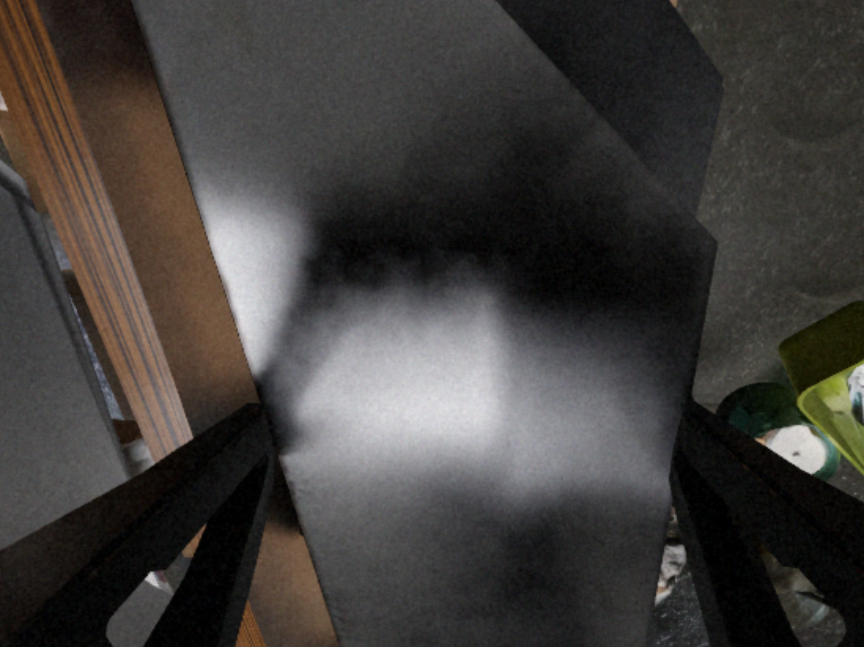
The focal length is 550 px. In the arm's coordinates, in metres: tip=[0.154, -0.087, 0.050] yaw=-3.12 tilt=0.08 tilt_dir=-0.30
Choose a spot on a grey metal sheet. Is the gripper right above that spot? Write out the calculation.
Grey metal sheet: at (36, 219)
Where the gripper would land: (492, 243)
Gap right in the picture ~ -0.151 m
Gap up in the picture ~ 0.021 m
Picture right, in the arm's axes = (cos(yaw), sin(yaw)) = (cos(-3.12), sin(-3.12)) = (-1.000, -0.022)
Picture up, in the arm's axes = (-sin(yaw), cos(yaw)) = (0.022, -1.000)
Move = gap right * picture right + gap up * picture up = -0.151 * (-1.000, -0.022) + 0.021 * (0.022, -1.000) = (0.151, -0.018) m
New position = tip + move = (0.154, -0.087) + (0.151, -0.018) = (0.305, -0.105) m
Length of the move = sqrt(0.151**2 + (-0.018)**2) = 0.152 m
Lined up (within 0.02 m)? 0.152 >= 0.02, so no
